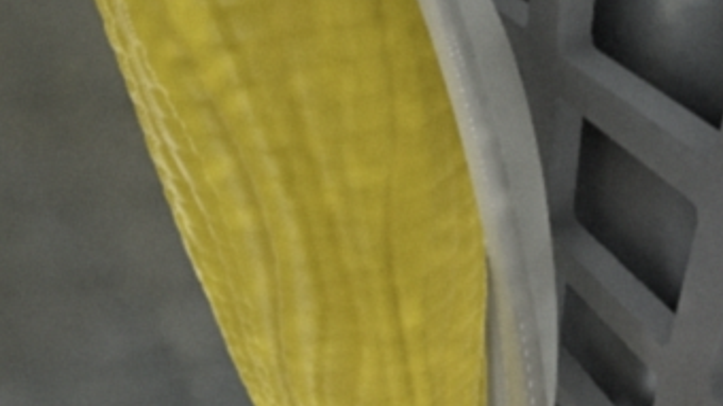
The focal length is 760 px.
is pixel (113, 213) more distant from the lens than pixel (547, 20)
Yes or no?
Yes

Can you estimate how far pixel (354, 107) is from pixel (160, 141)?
Approximately 0.032 m.

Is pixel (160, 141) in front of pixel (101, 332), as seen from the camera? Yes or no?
Yes

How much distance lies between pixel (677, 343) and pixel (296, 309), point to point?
0.056 m or so.

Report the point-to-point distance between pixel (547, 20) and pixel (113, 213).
About 0.165 m, straight-line.

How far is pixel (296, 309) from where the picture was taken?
0.119 m or so.

